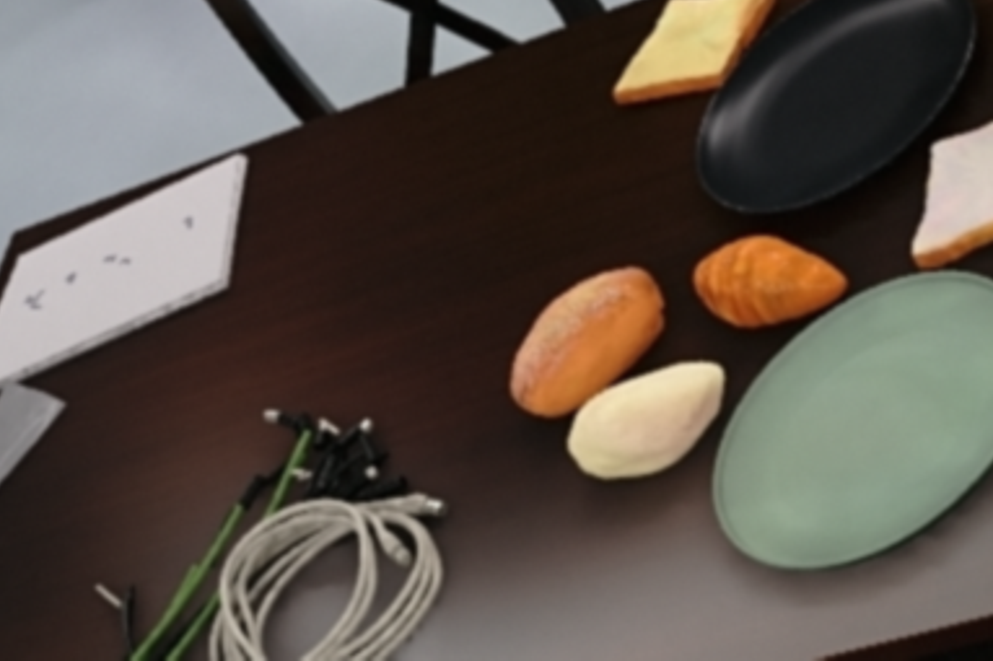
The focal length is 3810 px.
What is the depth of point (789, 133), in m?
2.990
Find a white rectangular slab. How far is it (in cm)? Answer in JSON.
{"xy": [50, 322], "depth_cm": 348.0}
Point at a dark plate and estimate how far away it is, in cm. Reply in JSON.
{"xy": [773, 143], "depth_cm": 299.3}
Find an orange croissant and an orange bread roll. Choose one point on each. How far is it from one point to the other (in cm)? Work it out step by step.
Orange croissant: at (779, 273), depth ≈ 280.8 cm
Orange bread roll: at (582, 369), depth ≈ 288.7 cm
Offset in the image plane ≈ 16.3 cm
Depth offset = 288.7 - 280.8 = 7.9 cm
Total distance = √(offset in the image plane² + depth offset²) = √(16.3² + 7.9²) = 18.1 cm
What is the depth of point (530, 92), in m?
3.277
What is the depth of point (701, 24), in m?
3.162
